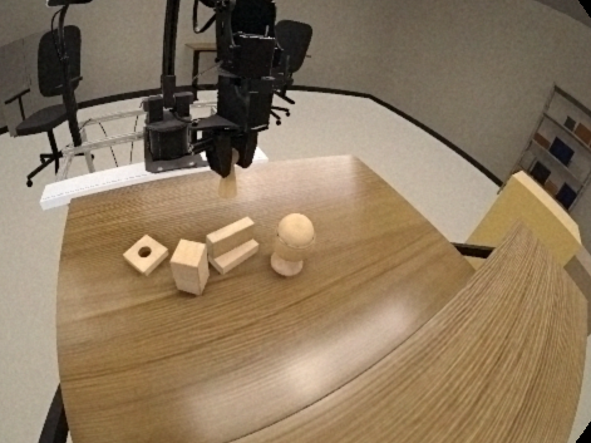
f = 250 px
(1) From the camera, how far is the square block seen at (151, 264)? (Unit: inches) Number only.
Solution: 10.4
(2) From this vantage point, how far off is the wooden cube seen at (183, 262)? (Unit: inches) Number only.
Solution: 8.8
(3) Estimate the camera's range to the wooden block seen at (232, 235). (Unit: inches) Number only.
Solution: 11.2
